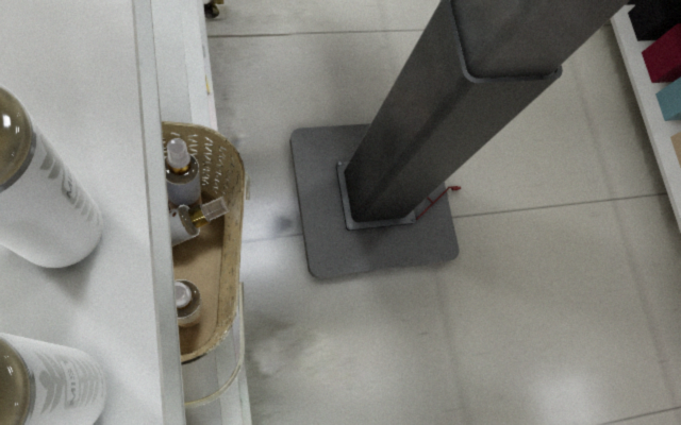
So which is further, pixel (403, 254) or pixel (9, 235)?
pixel (403, 254)
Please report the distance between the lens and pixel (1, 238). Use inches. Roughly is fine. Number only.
8
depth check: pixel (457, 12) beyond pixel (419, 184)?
nope
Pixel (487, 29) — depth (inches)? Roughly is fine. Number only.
29
